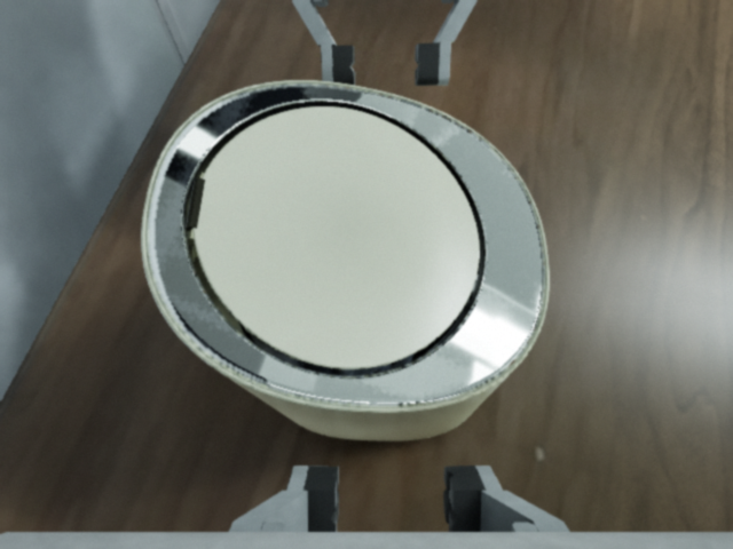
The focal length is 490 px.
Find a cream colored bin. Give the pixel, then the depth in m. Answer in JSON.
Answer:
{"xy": [299, 176], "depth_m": 0.173}

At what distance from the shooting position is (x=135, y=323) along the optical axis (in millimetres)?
302

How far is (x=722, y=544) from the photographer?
105 millimetres

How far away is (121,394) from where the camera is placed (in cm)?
28.7

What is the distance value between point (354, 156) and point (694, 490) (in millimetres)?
263

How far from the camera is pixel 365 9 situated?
0.395 m

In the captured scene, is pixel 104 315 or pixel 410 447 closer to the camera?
pixel 410 447

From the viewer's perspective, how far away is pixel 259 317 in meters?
0.153

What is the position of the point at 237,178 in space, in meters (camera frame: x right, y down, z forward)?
(-0.044, -0.033, 0.166)

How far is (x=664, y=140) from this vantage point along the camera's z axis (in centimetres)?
35.2

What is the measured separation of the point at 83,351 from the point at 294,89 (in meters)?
0.216

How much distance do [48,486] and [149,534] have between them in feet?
0.695

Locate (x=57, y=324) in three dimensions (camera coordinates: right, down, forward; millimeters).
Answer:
(-191, 31, 302)

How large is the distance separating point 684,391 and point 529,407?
3.67 inches

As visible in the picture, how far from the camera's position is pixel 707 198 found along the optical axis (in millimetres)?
335

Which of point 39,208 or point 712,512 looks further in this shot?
point 39,208

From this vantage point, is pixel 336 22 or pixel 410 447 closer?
pixel 410 447

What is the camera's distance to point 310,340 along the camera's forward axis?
0.155 metres
